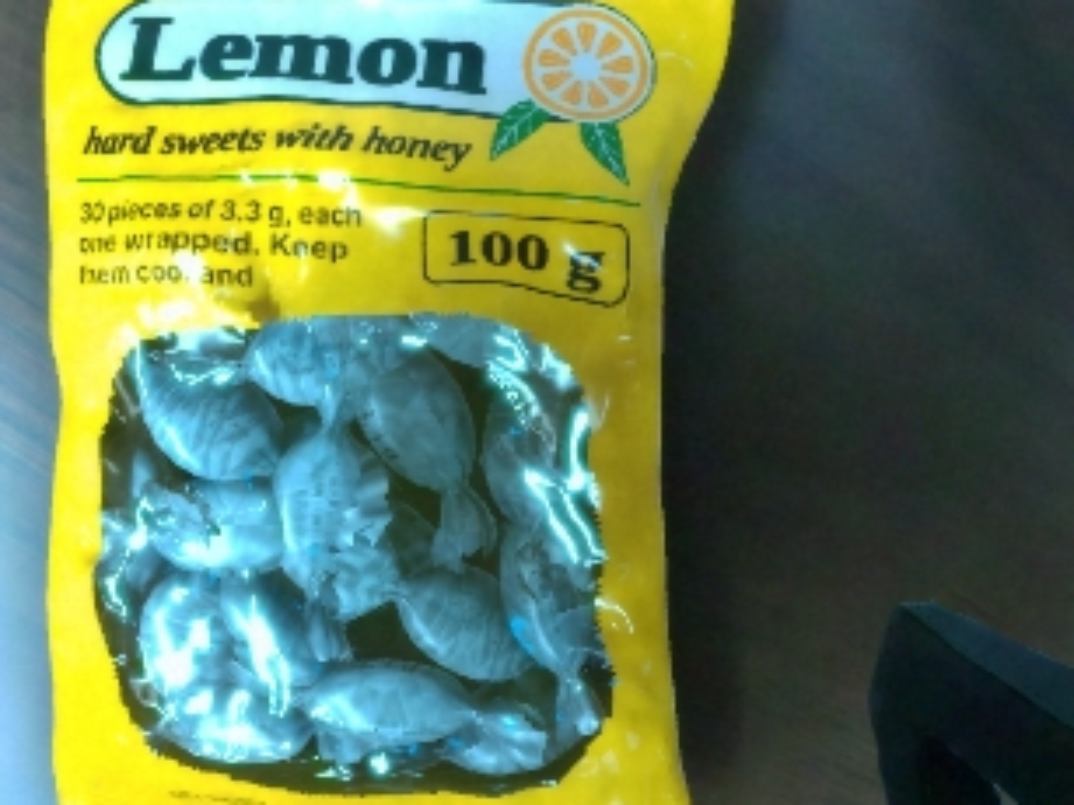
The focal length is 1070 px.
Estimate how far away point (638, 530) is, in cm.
15.4
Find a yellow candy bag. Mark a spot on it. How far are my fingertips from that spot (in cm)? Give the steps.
Where the fingertips would meet: at (418, 686), depth ≈ 9.4 cm
Yellow candy bag: at (463, 281), depth ≈ 15.4 cm
Forward = object depth - fingertip depth = 15.4 - 9.4 = 6.0 cm
Right of the fingertips ≈ 0.7 cm
Down from the fingertips ≈ -3.9 cm
Distance = √(forward² + right² + down²) = √(6.0² + 0.7² + (-3.9)²) = 7.2 cm
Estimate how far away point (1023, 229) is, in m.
0.19
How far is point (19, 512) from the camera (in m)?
0.18
